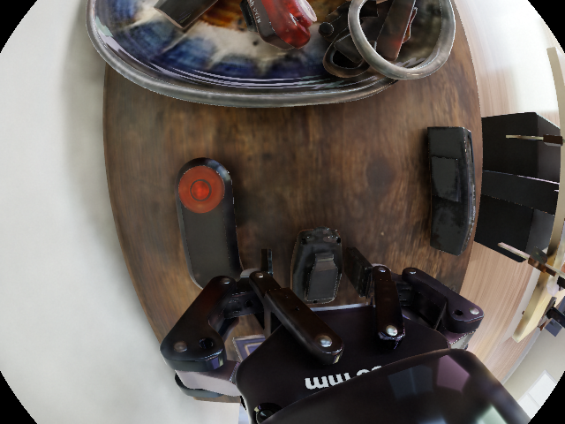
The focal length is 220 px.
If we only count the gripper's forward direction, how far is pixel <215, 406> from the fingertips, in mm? 51 mm
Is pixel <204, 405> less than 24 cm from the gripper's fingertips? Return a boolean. false
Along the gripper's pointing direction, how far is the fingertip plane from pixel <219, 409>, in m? 0.056 m
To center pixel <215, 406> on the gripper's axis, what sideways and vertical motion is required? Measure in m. left: 0.140 m, then down: 0.347 m
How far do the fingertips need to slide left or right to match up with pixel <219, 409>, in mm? left: 139 mm
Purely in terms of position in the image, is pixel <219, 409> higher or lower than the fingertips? lower
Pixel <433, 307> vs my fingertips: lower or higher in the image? lower
